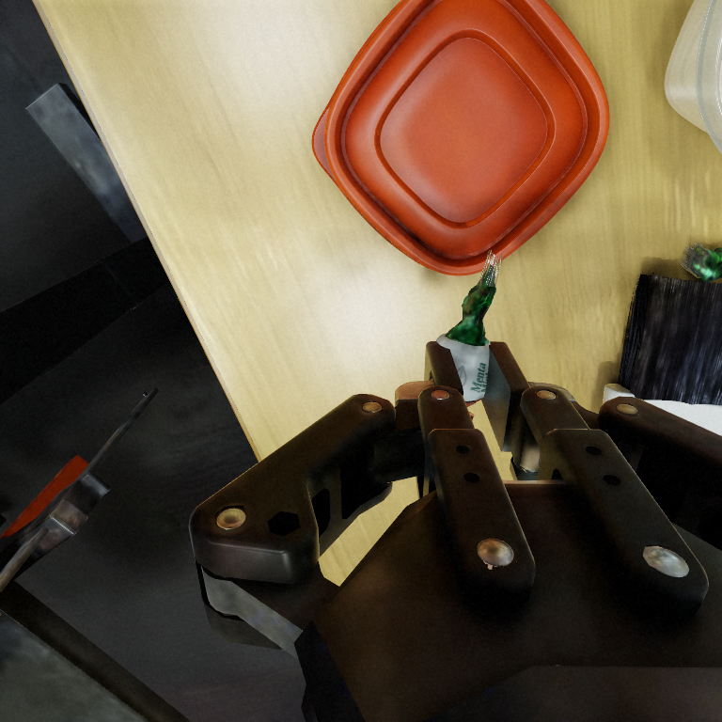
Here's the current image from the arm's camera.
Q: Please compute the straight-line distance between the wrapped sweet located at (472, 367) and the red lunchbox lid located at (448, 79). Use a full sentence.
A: The distance from the wrapped sweet located at (472, 367) to the red lunchbox lid located at (448, 79) is 13.3 centimetres.
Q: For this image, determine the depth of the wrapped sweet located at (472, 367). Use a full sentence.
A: The wrapped sweet located at (472, 367) is at a depth of 16.1 centimetres.
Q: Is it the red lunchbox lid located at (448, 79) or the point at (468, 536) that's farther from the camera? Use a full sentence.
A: Comparing the point at (468, 536) and the red lunchbox lid located at (448, 79), the more distant object is the red lunchbox lid located at (448, 79).
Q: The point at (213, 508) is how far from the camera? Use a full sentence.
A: Relative to the camera, the point at (213, 508) sits at a depth of 8.9 centimetres.
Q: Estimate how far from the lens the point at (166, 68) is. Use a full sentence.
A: From where the picture was taken, the point at (166, 68) is about 21.5 centimetres away.
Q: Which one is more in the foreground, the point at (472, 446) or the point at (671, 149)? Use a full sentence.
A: The point at (472, 446) and the point at (671, 149) differ in depth, and the closer of them is the point at (472, 446).
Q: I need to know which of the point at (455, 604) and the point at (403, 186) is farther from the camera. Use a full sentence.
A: Of the point at (455, 604) and the point at (403, 186), the one sitting further away is the point at (403, 186).
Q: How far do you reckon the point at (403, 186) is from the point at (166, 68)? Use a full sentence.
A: The distance of the point at (403, 186) from the point at (166, 68) is about 11.8 centimetres.
